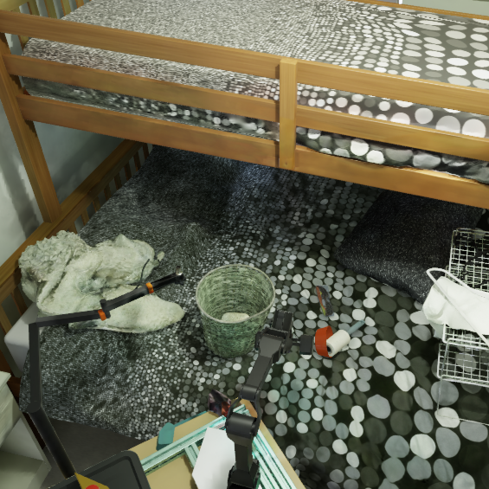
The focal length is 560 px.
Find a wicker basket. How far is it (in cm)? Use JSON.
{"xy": [228, 345], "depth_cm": 200.5}
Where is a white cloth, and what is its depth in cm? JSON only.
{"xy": [473, 303], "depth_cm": 183.6}
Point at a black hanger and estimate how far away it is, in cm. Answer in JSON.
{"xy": [475, 256], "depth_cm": 202.8}
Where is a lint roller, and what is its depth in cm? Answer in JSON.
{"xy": [344, 338], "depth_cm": 211.3}
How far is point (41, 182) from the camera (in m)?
2.206
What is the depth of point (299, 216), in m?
2.695
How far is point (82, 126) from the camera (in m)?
1.986
